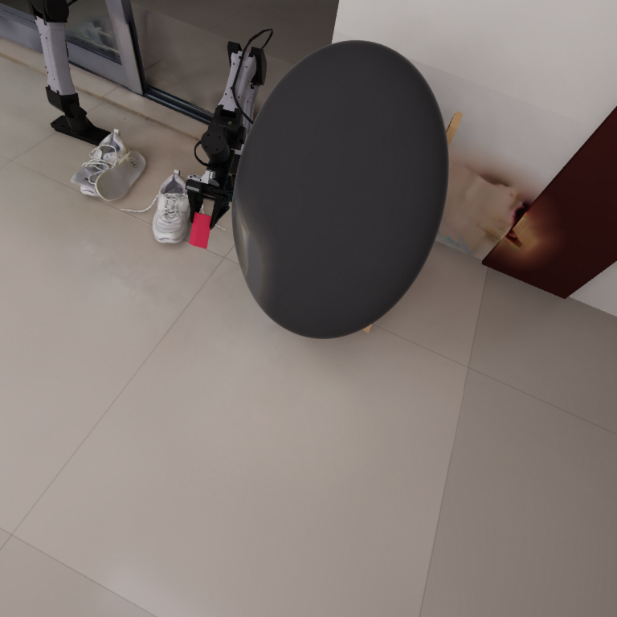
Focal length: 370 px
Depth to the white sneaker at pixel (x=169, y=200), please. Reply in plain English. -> Its depth is about 112.5 centimetres.
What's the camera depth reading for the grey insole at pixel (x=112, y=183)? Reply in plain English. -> Around 116.8 centimetres.
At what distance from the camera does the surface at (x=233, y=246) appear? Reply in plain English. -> I'd estimate 116.1 centimetres.
